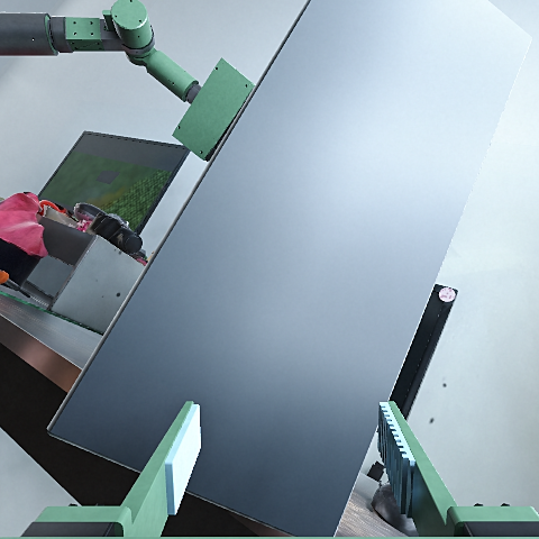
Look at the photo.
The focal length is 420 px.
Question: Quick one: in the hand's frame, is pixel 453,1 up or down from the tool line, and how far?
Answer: In the end effector's frame, the vertical correction needed to align with pixel 453,1 is 259 mm up.

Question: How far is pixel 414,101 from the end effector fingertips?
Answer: The separation between the fingertips and pixel 414,101 measures 237 mm.

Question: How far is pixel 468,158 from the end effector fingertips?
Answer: The separation between the fingertips and pixel 468,158 measures 231 mm.

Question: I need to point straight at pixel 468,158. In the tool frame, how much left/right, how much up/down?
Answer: Aligning the claw with pixel 468,158 in the end effector's frame takes 131 mm right and 137 mm up.

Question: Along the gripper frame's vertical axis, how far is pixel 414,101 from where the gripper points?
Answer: The up/down move of the end effector in its own frame that lines it up with pixel 414,101 is 177 mm up.

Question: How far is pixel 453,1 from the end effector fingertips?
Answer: The separation between the fingertips and pixel 453,1 measures 332 mm.

